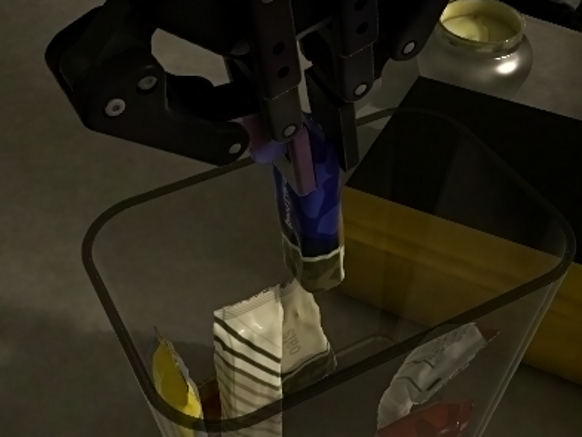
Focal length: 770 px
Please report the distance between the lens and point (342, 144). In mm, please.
Estimated at 262 millimeters.
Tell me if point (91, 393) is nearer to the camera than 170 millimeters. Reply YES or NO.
NO
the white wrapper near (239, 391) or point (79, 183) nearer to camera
The white wrapper near (239, 391), I think.
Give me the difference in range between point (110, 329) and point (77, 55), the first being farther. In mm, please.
By about 240 millimeters.
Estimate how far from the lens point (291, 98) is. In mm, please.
Its depth is about 224 millimeters.
